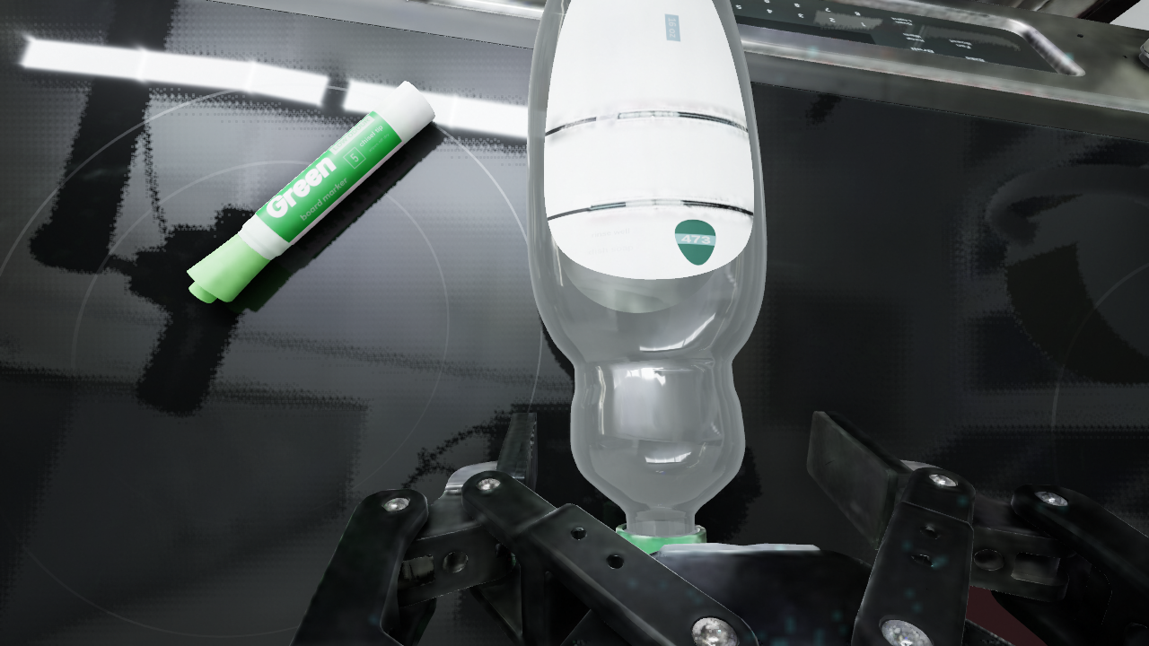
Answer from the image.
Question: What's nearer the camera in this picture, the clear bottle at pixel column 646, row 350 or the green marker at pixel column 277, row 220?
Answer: clear bottle

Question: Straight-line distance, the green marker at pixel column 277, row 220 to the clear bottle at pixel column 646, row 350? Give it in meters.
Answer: 0.154

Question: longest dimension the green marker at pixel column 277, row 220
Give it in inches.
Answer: 3.7

